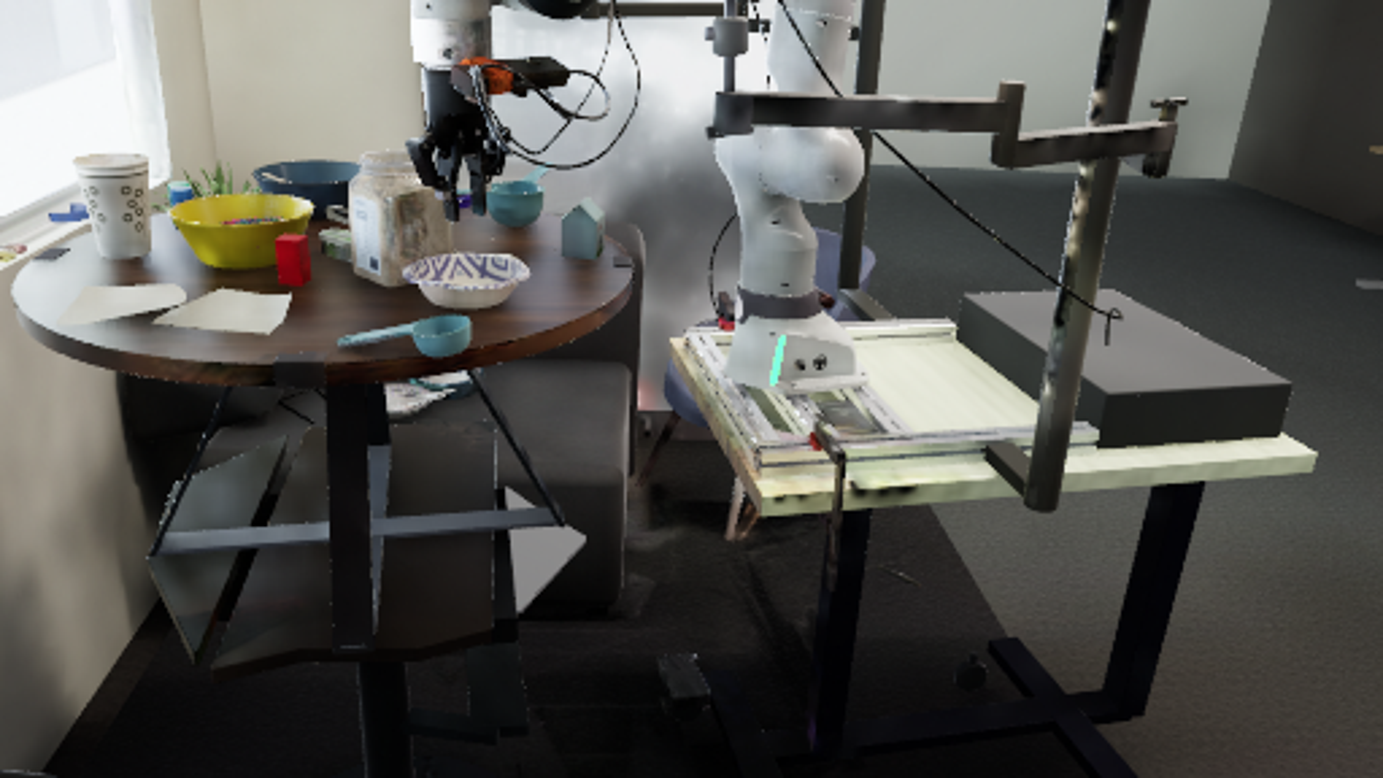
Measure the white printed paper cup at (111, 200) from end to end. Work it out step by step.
True span ≈ 14.6 cm
Edges: (108, 151), (115, 259)
Span in the image = √((115 − 108)² + (259 − 151)²) = 108 px
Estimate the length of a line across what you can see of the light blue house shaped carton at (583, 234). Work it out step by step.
True span ≈ 8.1 cm
Edges: (583, 199), (583, 258)
Span in the image = 258 − 199 = 59 px
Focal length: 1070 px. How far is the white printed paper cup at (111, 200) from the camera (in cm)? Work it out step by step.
Distance = focal length × true span / span in the image = 1070 × 14.6 / 108 = 144.6 cm
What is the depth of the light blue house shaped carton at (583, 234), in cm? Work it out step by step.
Distance = focal length × true span / span in the image = 1070 × 8.1 / 59 = 146.9 cm
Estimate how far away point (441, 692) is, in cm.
226.3
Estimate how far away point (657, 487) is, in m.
3.186
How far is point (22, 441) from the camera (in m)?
2.051
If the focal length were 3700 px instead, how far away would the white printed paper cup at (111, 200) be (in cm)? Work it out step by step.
Distance = focal length × true span / span in the image = 3700 × 14.6 / 108 = 500.2 cm
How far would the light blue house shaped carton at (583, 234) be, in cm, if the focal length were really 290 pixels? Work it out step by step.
Distance = focal length × true span / span in the image = 290 × 8.1 / 59 = 39.8 cm
